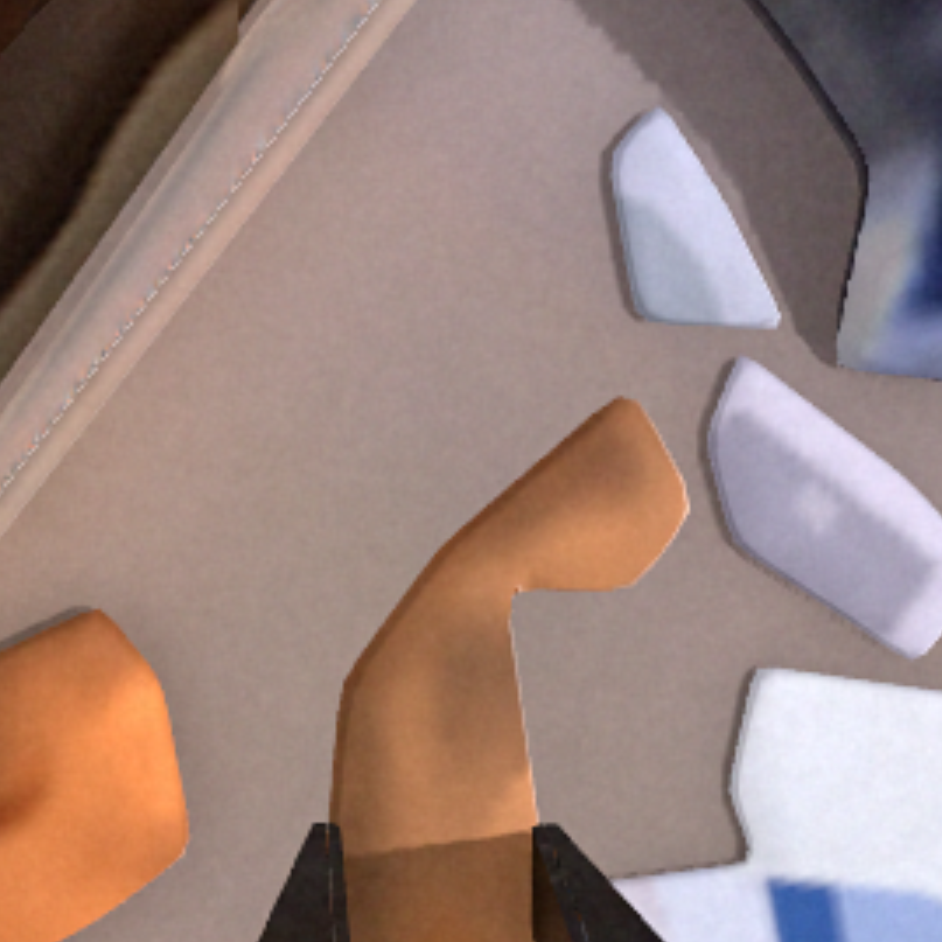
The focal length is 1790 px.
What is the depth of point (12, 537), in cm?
22.9
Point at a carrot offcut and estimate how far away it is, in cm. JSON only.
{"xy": [400, 723], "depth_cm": 15.3}
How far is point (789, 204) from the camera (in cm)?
22.0
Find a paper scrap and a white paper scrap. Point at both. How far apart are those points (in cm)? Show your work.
Paper scrap: at (901, 558), depth ≈ 22.5 cm
White paper scrap: at (705, 243), depth ≈ 21.9 cm
Difference across the image ≈ 4.7 cm
Depth difference = 22.5 - 21.9 = 0.6 cm
Total distance = sqrt(difference across the image^2 + depth difference^2) = sqrt(4.7^2 + 0.6^2) = 4.7 cm
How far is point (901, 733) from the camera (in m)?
0.23
